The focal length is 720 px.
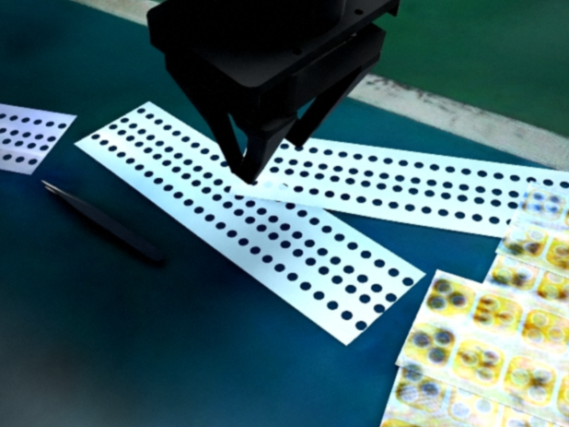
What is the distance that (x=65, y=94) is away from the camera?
0.65 metres

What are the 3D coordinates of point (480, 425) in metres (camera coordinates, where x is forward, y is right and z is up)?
(0.397, 0.108, -0.117)

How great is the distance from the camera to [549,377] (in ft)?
1.36

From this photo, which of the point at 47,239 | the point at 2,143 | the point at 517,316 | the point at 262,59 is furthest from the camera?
the point at 2,143

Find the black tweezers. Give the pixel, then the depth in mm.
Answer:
[87,213], 527 mm

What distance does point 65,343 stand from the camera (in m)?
0.45

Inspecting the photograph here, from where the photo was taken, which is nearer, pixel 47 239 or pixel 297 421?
pixel 297 421

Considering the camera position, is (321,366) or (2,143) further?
(2,143)

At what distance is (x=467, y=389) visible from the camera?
16.23 inches

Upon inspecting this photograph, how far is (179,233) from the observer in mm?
518

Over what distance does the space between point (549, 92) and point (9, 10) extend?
1.813ft

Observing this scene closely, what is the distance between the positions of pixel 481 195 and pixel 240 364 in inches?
8.72

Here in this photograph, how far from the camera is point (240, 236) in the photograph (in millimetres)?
511

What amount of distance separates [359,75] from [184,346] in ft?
0.68

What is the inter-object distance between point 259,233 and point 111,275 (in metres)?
0.11

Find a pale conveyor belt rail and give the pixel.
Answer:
(438, 112)

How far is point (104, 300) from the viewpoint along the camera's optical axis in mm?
478

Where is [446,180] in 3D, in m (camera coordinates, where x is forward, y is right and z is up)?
(0.542, 0.122, 0.025)

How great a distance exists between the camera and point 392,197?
531mm

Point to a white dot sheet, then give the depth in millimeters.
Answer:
(338,179), 547 millimeters
